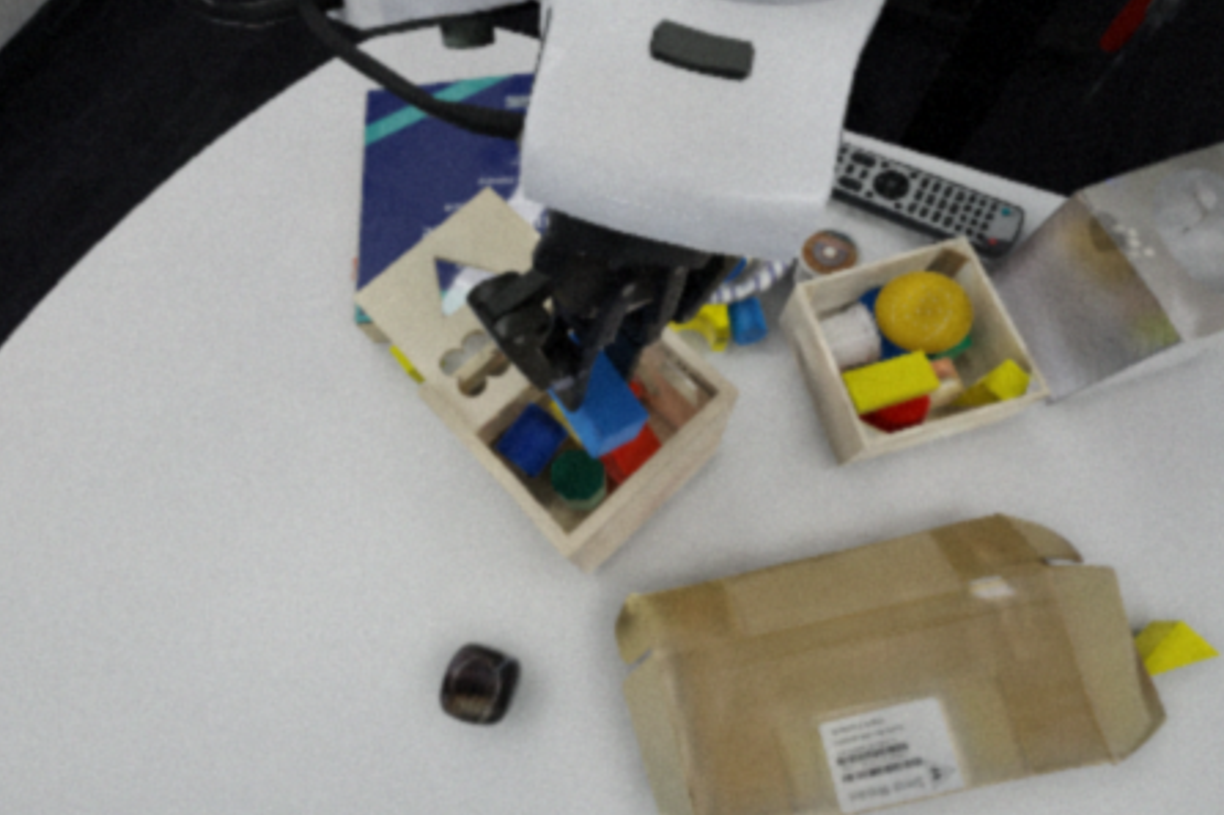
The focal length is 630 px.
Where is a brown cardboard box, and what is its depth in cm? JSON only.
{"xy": [956, 629], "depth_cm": 39.5}
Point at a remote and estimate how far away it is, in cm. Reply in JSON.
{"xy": [907, 207], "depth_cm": 52.9}
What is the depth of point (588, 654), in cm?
46.6
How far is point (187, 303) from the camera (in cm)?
59.7
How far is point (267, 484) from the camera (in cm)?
53.3
